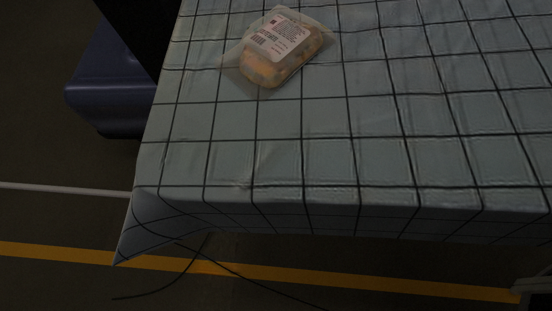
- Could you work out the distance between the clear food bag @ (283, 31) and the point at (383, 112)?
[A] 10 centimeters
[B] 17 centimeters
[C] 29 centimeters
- [B]
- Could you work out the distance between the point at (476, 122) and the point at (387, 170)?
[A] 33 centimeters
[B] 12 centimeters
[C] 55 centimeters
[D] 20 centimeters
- [B]
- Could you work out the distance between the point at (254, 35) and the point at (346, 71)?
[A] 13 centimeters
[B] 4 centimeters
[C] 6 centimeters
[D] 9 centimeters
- [A]
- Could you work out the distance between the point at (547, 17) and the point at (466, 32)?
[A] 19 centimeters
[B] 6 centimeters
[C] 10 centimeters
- [C]
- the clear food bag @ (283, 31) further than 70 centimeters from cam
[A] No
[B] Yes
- [A]
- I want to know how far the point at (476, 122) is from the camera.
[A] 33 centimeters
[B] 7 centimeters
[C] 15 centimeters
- [A]
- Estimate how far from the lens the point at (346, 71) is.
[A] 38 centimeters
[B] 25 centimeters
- [A]
